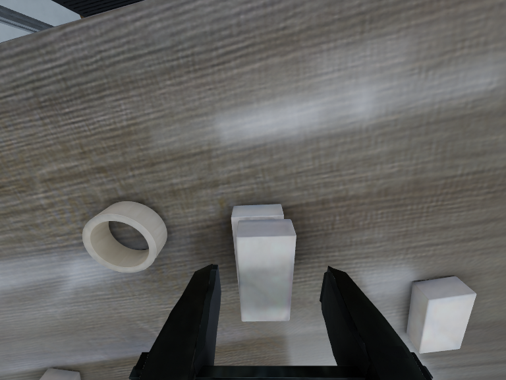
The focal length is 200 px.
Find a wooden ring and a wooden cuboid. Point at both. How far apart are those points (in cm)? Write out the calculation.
Wooden ring: pixel (147, 222), depth ~ 11.2 cm
Wooden cuboid: pixel (268, 300), depth ~ 10.9 cm
Difference in the image plane ~ 8.0 cm
Depth difference = 11.2 - 10.9 = 0.3 cm
Total distance = sqrt(difference in the image plane**2 + depth difference**2) = sqrt(8.0**2 + 0.3**2) = 8.0 cm
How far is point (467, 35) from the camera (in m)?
0.087
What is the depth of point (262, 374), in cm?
6.6
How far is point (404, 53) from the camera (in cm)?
9.0
